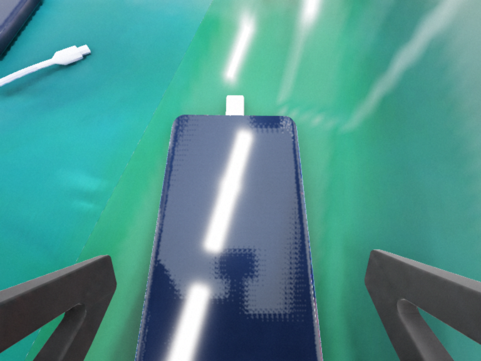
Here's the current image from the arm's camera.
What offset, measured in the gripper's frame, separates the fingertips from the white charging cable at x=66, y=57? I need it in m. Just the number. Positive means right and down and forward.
(-0.120, -0.088, +0.105)
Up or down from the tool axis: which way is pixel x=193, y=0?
up
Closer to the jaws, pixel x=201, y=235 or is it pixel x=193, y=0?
pixel x=201, y=235
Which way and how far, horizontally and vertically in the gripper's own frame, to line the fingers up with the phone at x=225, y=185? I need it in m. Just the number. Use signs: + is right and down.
(-0.007, -0.016)
